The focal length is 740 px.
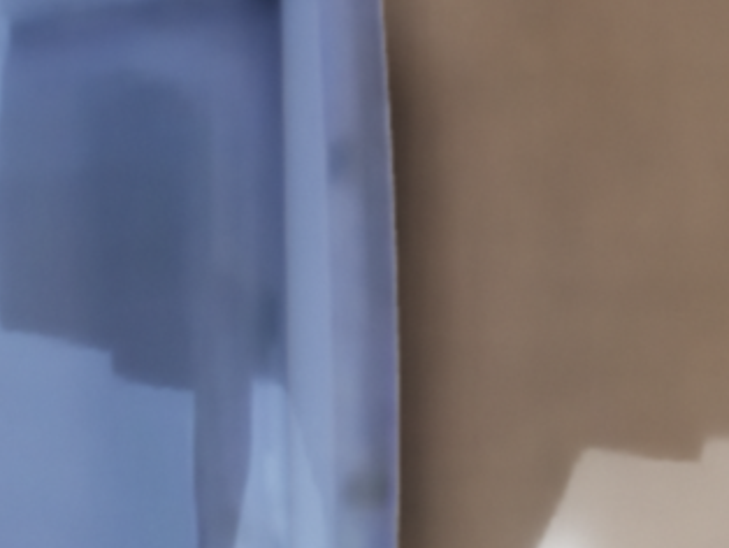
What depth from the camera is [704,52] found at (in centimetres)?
11.3

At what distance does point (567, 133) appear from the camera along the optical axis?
11.8 cm

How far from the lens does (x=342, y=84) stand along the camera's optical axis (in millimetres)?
90

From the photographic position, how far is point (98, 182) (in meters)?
0.128

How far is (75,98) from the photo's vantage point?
128 mm

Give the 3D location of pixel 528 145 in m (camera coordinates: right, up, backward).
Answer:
(0.027, 0.021, -0.119)

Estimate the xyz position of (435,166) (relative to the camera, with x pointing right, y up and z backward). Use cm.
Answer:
(1.2, 1.8, -12.2)

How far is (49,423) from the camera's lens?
13.3 cm

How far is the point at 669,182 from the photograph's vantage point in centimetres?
11.6

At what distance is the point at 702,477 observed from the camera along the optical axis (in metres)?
0.117

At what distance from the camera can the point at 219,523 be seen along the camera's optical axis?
12.9cm

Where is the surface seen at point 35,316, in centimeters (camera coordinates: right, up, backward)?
(-6.3, -0.8, -13.2)
